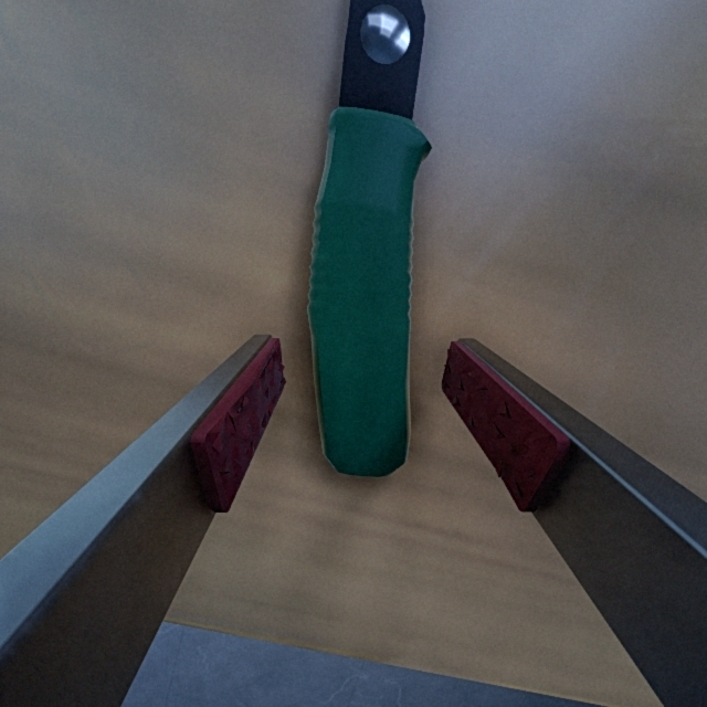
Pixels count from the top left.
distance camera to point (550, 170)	8.1 cm
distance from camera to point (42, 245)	8.1 cm
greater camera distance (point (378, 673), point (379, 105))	Point (378, 673)
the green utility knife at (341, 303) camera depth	6.9 cm
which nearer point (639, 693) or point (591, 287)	Point (591, 287)
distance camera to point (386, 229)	6.6 cm
